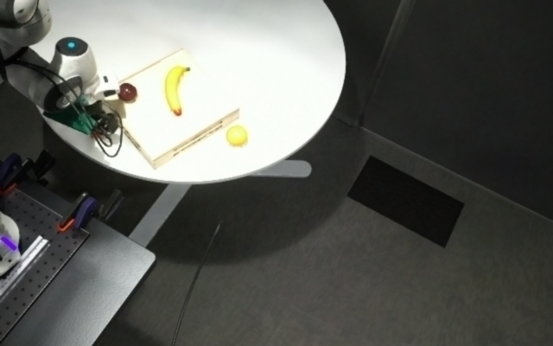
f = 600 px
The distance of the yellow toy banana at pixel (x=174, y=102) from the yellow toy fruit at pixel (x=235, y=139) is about 0.20 m.
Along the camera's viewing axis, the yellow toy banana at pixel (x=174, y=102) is 1.67 m out.
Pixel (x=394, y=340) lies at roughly 2.24 m from the camera.
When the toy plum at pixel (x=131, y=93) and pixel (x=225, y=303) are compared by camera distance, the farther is pixel (x=225, y=303).
